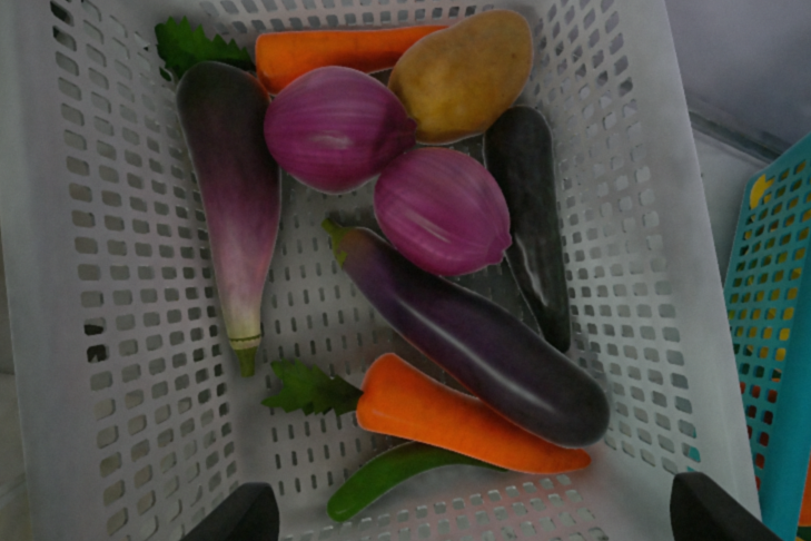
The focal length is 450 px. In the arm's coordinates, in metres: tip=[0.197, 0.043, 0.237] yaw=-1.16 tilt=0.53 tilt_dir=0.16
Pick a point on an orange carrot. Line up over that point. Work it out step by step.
Orange carrot: pixel (434, 414)
Spot straight below the gripper: (424, 365)
Offset right in the picture ≈ 0.003 m
Offset up in the picture ≈ -0.019 m
Picture right, in the arm's axes = (cos(yaw), sin(yaw)) = (cos(-1.16), sin(-1.16)) = (0.399, -0.917)
Picture up, in the arm's axes = (-sin(yaw), cos(yaw)) = (0.917, 0.399)
Move = offset right × picture right + offset up × picture up = 0.003 × (0.399, -0.917) + (-0.019) × (0.917, 0.399) = (-0.016, -0.010) m
Target = tip + move = (0.197, 0.043) + (-0.016, -0.010) = (0.181, 0.033) m
Distance to move = √((-0.016)² + (-0.010)²) = 0.019 m
Lined up already (within 0.02 m)? 0.019 < 0.02, so yes
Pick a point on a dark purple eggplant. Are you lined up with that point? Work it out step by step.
Dark purple eggplant: pixel (513, 363)
Spot straight below the gripper: (424, 365)
Offset right in the picture ≈ 0.042 m
Offset up in the picture ≈ 0.008 m
Picture right, in the arm's axes = (cos(yaw), sin(yaw)) = (cos(-1.16), sin(-1.16)) = (0.399, -0.917)
Picture up, in the arm's axes = (-sin(yaw), cos(yaw)) = (0.917, 0.399)
Move = offset right × picture right + offset up × picture up = 0.042 × (0.399, -0.917) + 0.008 × (0.917, 0.399) = (0.024, -0.035) m
Target = tip + move = (0.197, 0.043) + (0.024, -0.035) = (0.221, 0.008) m
Distance to move = √(0.024² + (-0.035)²) = 0.042 m
Lined up (within 0.02 m)? 0.042 ≥ 0.02, so no
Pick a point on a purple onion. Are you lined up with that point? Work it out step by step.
Purple onion: pixel (416, 193)
Spot straight below the gripper: (424, 365)
Offset right in the picture ≈ -0.006 m
Offset up in the picture ≈ 0.091 m
Picture right, in the arm's axes = (cos(yaw), sin(yaw)) = (cos(-1.16), sin(-1.16)) = (0.399, -0.917)
Picture up, in the arm's axes = (-sin(yaw), cos(yaw)) = (0.917, 0.399)
Move = offset right × picture right + offset up × picture up = -0.006 × (0.399, -0.917) + 0.091 × (0.917, 0.399) = (0.081, 0.042) m
Target = tip + move = (0.197, 0.043) + (0.081, 0.042) = (0.278, 0.085) m
Distance to move = √(0.081² + 0.042²) = 0.091 m
Lined up (within 0.02 m)? 0.091 ≥ 0.02, so no
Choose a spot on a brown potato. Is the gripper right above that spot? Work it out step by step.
Brown potato: pixel (457, 74)
Spot straight below the gripper: (424, 365)
Offset right in the picture ≈ 0.016 m
Offset up in the picture ≈ 0.155 m
Picture right, in the arm's axes = (cos(yaw), sin(yaw)) = (cos(-1.16), sin(-1.16)) = (0.399, -0.917)
Picture up, in the arm's axes = (-sin(yaw), cos(yaw)) = (0.917, 0.399)
Move = offset right × picture right + offset up × picture up = 0.016 × (0.399, -0.917) + 0.155 × (0.917, 0.399) = (0.149, 0.047) m
Target = tip + move = (0.197, 0.043) + (0.149, 0.047) = (0.346, 0.090) m
Distance to move = √(0.149² + 0.047²) = 0.156 m
Lined up (within 0.02 m)? 0.156 ≥ 0.02, so no
